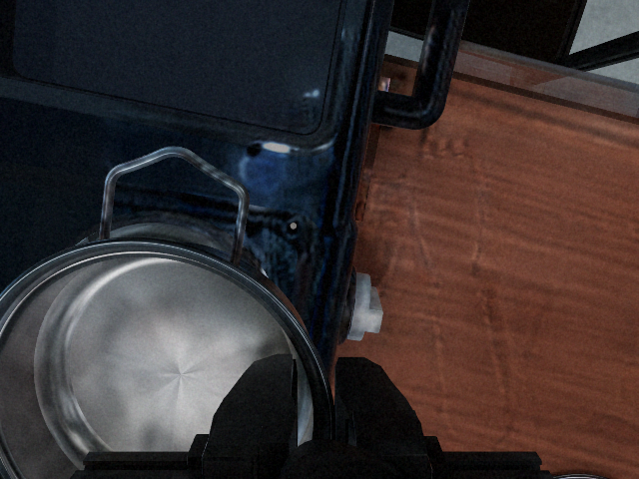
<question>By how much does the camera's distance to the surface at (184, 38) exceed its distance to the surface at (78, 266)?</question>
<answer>2.9 inches</answer>
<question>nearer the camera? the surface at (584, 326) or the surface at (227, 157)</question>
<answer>The surface at (227, 157)</answer>
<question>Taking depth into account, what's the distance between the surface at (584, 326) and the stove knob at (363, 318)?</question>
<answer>4.4 inches</answer>
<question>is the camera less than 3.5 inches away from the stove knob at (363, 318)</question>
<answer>No</answer>
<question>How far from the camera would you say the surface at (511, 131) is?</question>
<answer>9.2 inches</answer>
